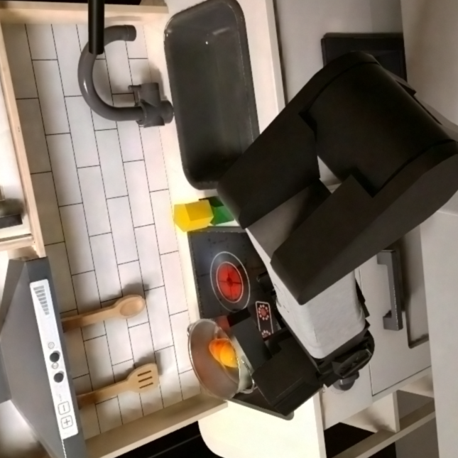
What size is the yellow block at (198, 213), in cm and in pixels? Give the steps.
Actual size ≈ 5.3 cm
Edges: (174, 219), (212, 211)
Size in pixels = √((212 − 174)² + (219 − 211)²) = 39 px
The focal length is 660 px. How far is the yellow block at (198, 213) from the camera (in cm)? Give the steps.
Depth = focal length × actual size ÷ size in pixels = 660 × 5.3 ÷ 39 = 89.7 cm
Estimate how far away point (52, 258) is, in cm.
92.1
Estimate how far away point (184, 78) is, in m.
0.963
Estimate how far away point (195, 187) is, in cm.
97.0
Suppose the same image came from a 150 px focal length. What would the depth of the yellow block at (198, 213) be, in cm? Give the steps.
Depth = focal length × actual size ÷ size in pixels = 150 × 5.3 ÷ 39 = 20.4 cm
